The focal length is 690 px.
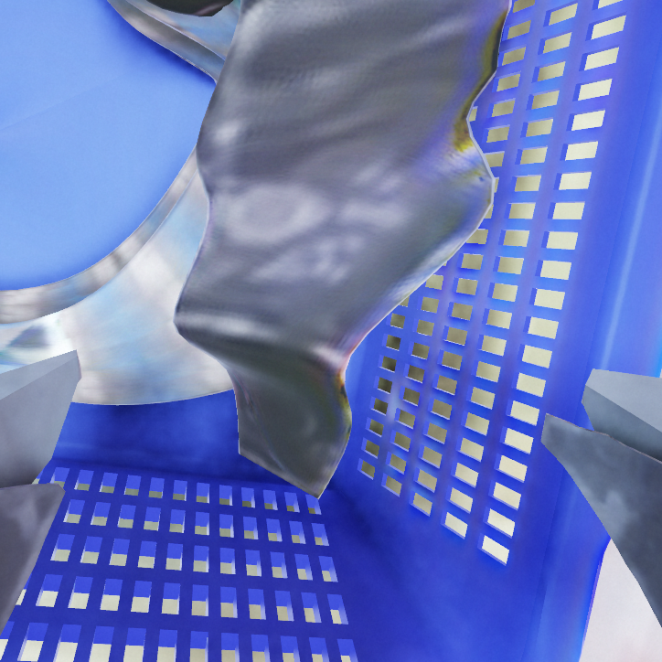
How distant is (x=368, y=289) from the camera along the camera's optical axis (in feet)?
0.569

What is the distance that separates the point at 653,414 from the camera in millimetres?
87

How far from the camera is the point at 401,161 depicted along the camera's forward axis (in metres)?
0.179

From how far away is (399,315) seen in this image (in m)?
0.256

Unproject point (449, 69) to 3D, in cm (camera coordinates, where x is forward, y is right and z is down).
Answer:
(18.9, 3.2, -7.2)

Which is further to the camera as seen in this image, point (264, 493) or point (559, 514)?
point (264, 493)

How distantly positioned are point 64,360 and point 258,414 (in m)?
0.094

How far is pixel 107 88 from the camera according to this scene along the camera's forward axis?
0.223 m

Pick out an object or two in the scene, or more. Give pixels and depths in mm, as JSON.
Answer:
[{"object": "grey tie", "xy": [390, 196], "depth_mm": 176}]

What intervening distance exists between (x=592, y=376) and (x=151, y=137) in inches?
6.93

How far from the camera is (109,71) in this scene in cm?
22.2

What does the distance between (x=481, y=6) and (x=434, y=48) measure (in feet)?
0.069

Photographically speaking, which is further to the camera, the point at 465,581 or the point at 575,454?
the point at 465,581

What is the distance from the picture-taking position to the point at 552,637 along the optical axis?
160mm

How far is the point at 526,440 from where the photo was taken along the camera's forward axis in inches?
10.77

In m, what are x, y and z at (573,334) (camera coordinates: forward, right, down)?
(0.161, 0.057, 0.001)

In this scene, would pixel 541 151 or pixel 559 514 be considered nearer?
pixel 559 514

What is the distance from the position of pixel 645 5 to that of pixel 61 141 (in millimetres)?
171
